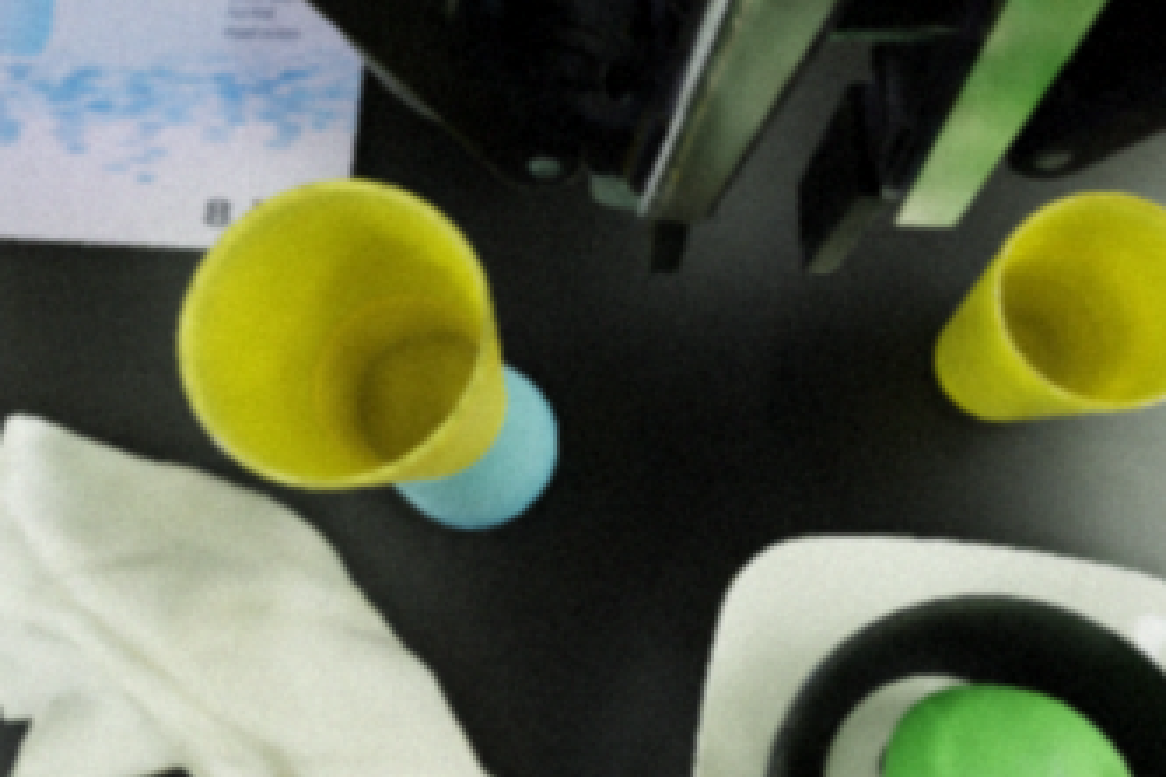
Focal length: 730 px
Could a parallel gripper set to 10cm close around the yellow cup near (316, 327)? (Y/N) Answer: Y
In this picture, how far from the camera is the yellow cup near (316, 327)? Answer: About 22.6cm from the camera.
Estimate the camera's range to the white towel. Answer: I'd say 26.4cm.
